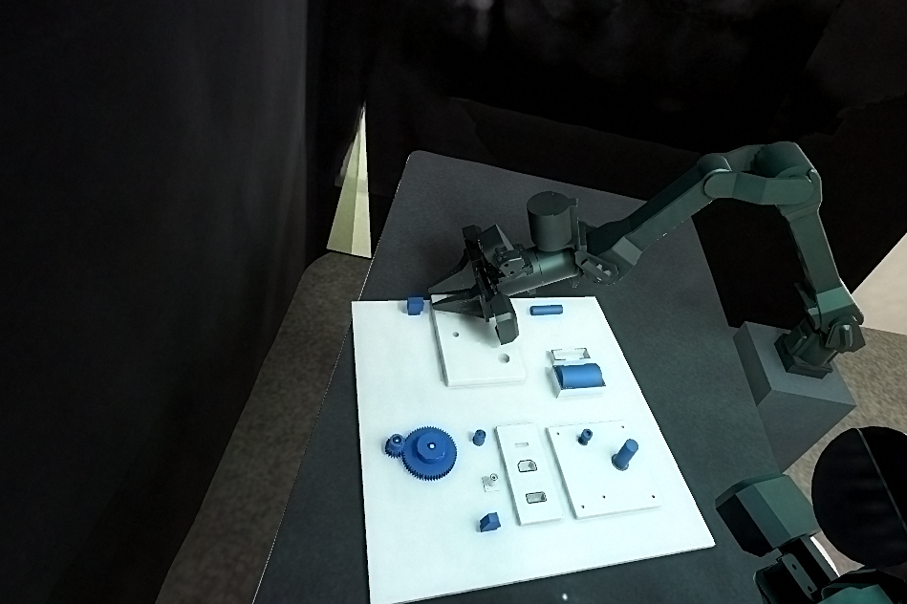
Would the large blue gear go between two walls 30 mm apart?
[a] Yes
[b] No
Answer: b
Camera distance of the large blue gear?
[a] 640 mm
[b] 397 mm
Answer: a
